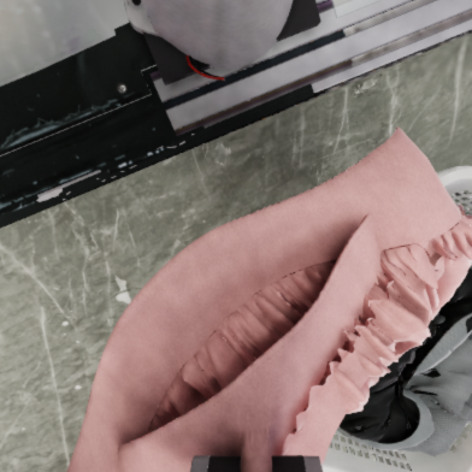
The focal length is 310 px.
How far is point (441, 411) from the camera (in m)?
0.387
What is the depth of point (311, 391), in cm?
12.0
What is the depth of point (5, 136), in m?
0.318
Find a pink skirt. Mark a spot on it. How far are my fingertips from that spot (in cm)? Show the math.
Where the fingertips would meet: pixel (255, 465), depth ≈ 9.9 cm
Pink skirt: pixel (266, 330), depth ≈ 12.9 cm
Ahead = object depth - fingertip depth = 12.9 - 9.9 = 3.0 cm
Right of the fingertips ≈ 0.5 cm
Down from the fingertips ≈ -3.5 cm
Distance = √(ahead² + right² + down²) = √(3.0² + 0.5² + (-3.5)²) = 4.6 cm
